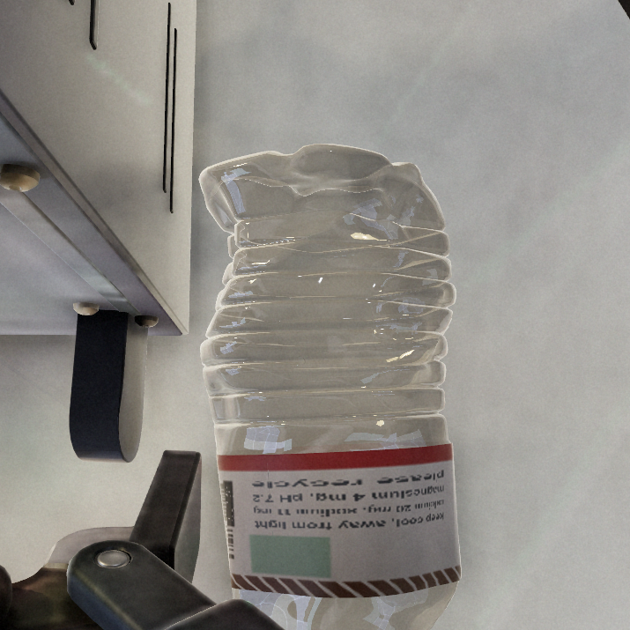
**Question:** Please report the distance between the lens and the empty clear bottle at <300, 389>. Tell me briefly.
**Answer:** Somewhere near 8.8 in.

**Question:** Would you say point <0, 280> sits under 11 in away from the camera?
**Answer:** Yes

**Question:** What's farther from the viewpoint: point <386, 468> or point <55, 10>? Tell me briefly.
**Answer:** Point <386, 468> is deeper.

